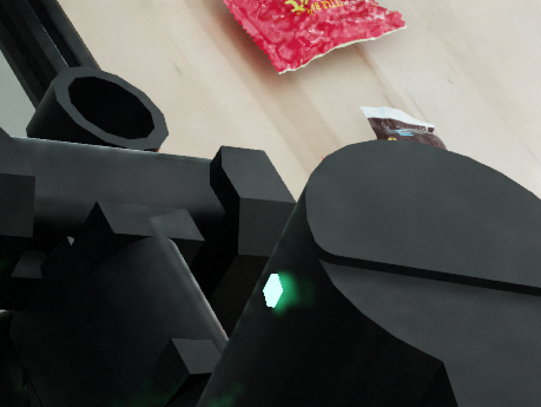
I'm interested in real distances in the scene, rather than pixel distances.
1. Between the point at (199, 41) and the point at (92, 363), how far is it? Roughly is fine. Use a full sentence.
As the crow flies, the point at (92, 363) to the point at (199, 41) is 45 centimeters.
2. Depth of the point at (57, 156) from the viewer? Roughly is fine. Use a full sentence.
The point at (57, 156) sits 50 centimeters from the camera.
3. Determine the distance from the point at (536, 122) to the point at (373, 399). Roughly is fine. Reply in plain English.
Straight-line distance, the point at (536, 122) to the point at (373, 399): 60 centimeters.
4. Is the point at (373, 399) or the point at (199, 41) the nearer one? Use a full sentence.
Of the point at (373, 399) and the point at (199, 41), the shallower in depth is the point at (373, 399).
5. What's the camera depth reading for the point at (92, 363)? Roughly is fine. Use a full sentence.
The estimated depth of the point at (92, 363) from the camera is 46 centimeters.
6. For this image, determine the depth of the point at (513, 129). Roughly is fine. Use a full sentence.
The camera's distance to the point at (513, 129) comes out to 94 centimeters.
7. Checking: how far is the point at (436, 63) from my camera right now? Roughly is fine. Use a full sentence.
The depth at the point at (436, 63) is 96 centimeters.
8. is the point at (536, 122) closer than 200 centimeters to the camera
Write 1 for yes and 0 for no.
1
